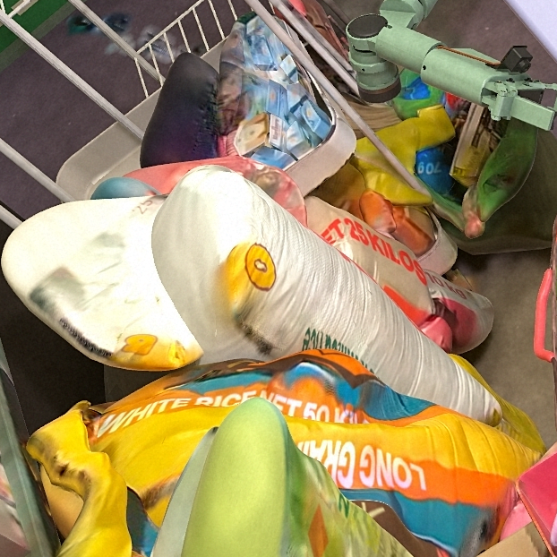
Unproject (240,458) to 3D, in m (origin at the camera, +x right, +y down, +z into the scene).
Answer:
(-0.035, 0.167, 1.520)

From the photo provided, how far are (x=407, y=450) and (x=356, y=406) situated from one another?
0.282ft

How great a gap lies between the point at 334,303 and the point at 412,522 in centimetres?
29.0

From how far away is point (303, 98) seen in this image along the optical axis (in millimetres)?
2288

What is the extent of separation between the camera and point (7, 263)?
6.270 ft

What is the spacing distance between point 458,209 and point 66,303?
79.7 cm

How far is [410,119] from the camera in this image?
241.3cm

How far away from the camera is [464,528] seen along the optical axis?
5.922 feet

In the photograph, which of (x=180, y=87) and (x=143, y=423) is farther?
(x=180, y=87)

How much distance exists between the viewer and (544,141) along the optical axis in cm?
254.9

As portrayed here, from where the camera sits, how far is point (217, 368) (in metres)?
1.854

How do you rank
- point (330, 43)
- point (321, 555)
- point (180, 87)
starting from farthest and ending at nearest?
point (330, 43)
point (180, 87)
point (321, 555)

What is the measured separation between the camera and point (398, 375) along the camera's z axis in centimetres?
203.6

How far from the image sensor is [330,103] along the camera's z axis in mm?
2308

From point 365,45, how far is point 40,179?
2.025 feet

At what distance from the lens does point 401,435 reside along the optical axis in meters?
1.827

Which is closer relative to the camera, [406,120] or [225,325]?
[225,325]

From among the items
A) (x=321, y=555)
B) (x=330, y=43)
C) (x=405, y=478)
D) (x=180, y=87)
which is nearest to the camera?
(x=321, y=555)

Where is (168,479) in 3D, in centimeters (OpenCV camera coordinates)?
(-11.8, 21.7, 175.9)

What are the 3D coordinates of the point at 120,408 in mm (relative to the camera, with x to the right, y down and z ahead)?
(-181, 149, 1864)

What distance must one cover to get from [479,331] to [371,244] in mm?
241

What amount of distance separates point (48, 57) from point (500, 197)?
679 mm

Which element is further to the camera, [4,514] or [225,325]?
[225,325]
